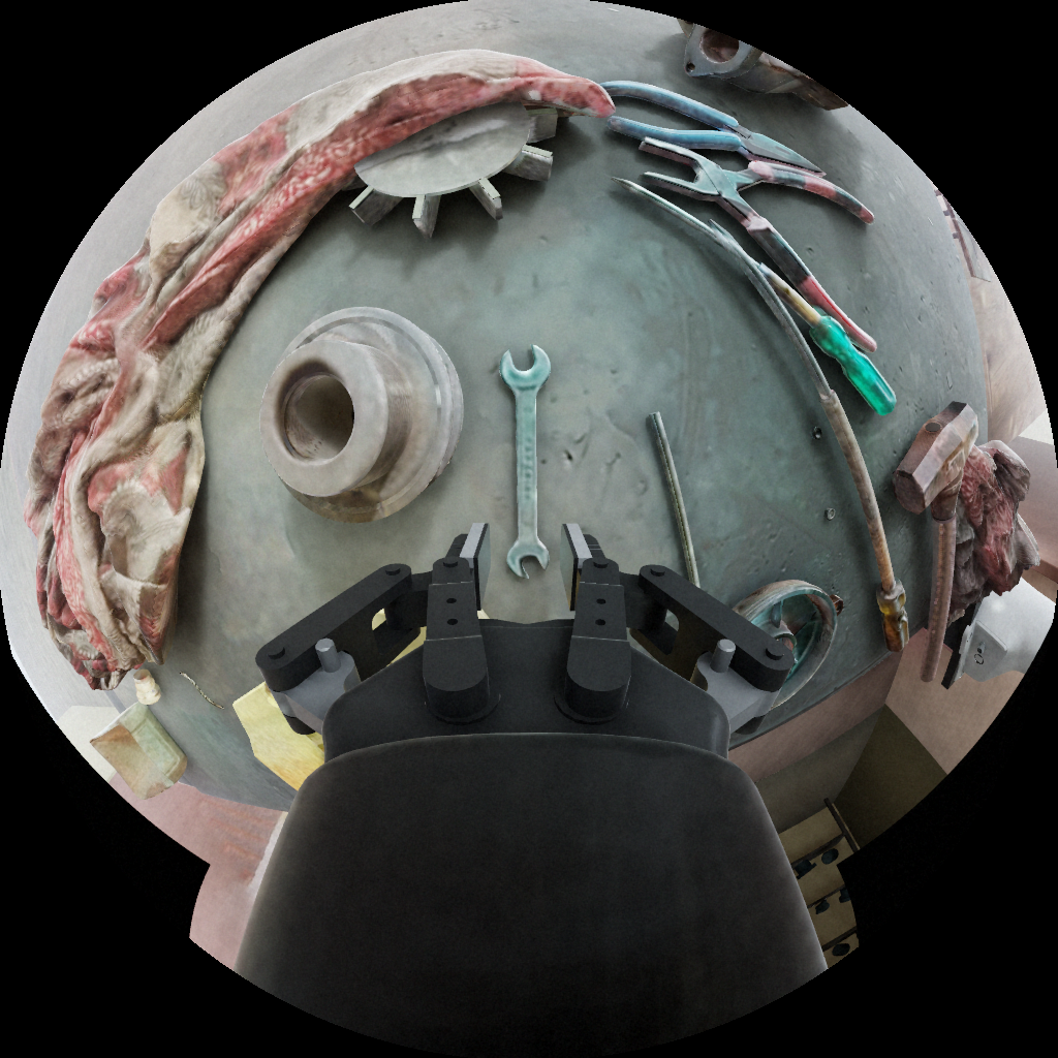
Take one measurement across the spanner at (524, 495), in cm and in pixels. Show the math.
Real size ≈ 10.7 cm
Opposite edges: (524, 371), (524, 578)
Size in the image = 578 - 371 = 207 px
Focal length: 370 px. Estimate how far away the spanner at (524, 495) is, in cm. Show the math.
Distance from the camera = focal length × real size / size in the image = 370 × 10.7 / 207 = 19.1 cm
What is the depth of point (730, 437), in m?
0.177
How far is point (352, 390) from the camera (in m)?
0.102
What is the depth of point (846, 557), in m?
0.203
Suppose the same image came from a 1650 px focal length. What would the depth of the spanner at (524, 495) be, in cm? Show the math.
Distance from the camera = focal length × real size / size in the image = 1650 × 10.7 / 207 = 85.3 cm
